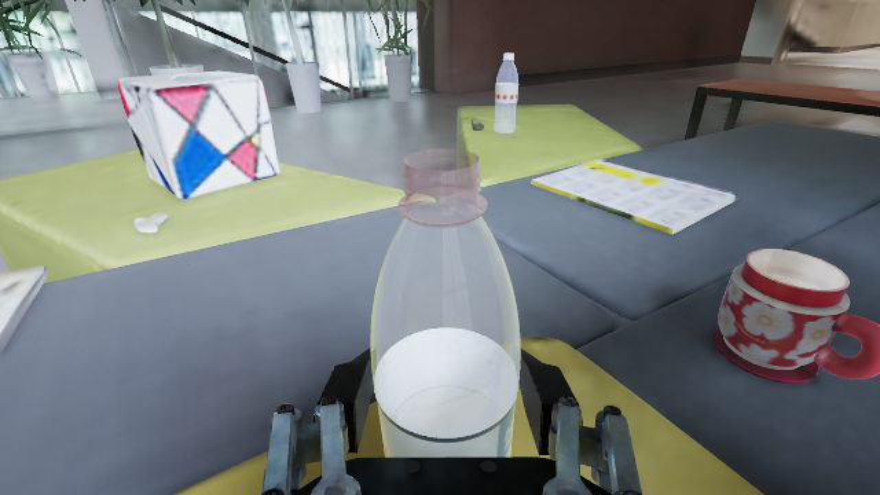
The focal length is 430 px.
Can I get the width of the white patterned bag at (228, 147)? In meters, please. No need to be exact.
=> 0.27 meters.
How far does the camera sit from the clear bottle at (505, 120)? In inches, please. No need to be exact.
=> 50 inches.
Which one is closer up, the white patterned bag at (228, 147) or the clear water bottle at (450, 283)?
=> The clear water bottle.
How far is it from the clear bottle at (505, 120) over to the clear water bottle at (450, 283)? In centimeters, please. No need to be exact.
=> 120 centimeters.
